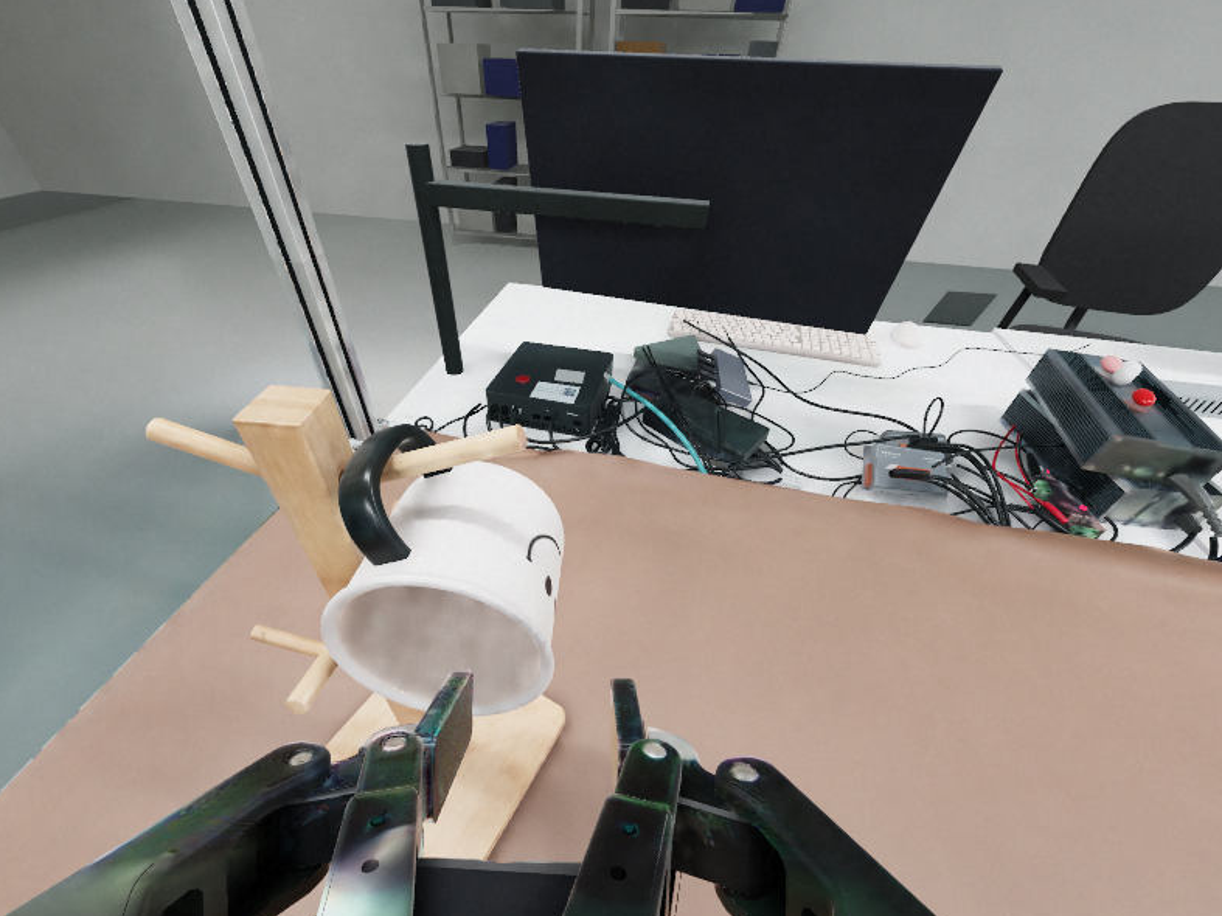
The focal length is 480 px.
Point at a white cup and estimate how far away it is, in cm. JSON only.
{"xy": [427, 604], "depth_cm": 25.9}
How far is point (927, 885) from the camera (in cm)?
34.7
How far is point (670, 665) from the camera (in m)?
0.468
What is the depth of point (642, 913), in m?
0.064
